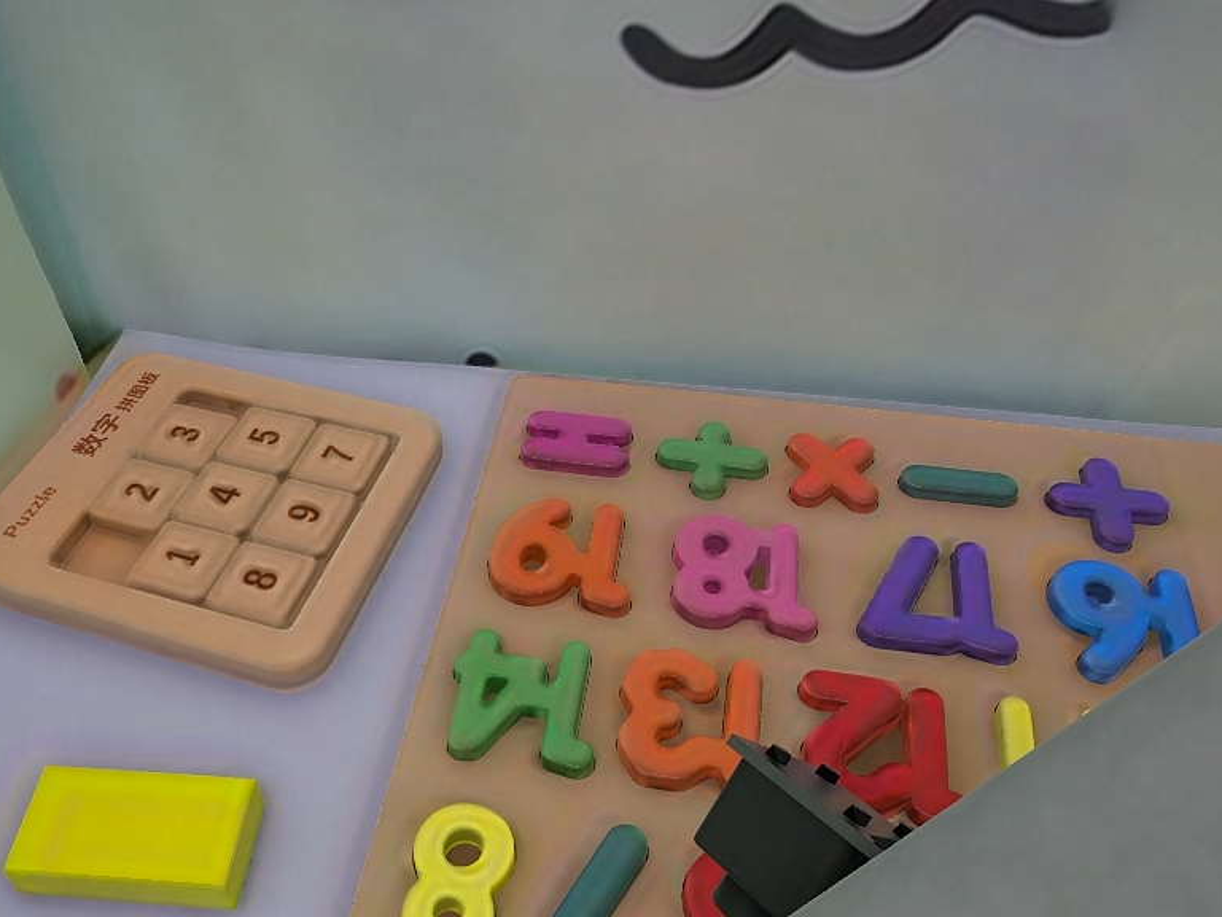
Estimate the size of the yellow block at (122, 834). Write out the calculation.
Actual size ≈ 6.1 cm
Endpoints: (20, 827), (252, 845)
Size in the image = √((252 − 20)² + (845 − 827)²) = 233 px
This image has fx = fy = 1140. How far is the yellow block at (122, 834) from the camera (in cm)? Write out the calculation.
Depth = focal length × actual size / size in the image = 1140 × 6.1 / 233 = 29.8 cm
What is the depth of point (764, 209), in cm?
38.8
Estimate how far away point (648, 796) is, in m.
0.308
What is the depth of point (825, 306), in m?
0.413
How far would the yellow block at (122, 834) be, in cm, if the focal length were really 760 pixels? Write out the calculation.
Depth = focal length × actual size / size in the image = 760 × 6.1 / 233 = 19.9 cm
